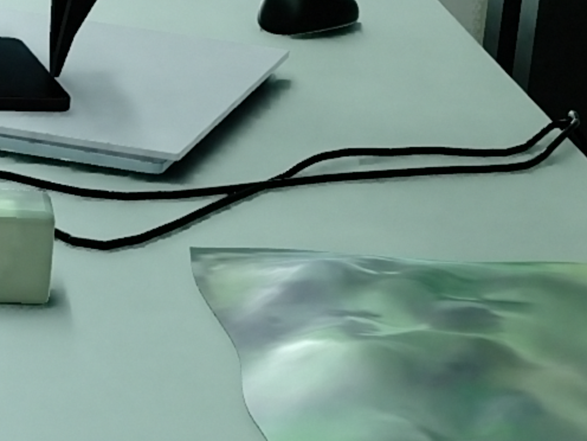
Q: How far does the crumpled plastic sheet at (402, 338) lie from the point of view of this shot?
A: 1.22m.
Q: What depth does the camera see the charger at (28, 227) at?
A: 1.24m.
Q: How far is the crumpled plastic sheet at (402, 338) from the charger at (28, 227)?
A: 0.19m.
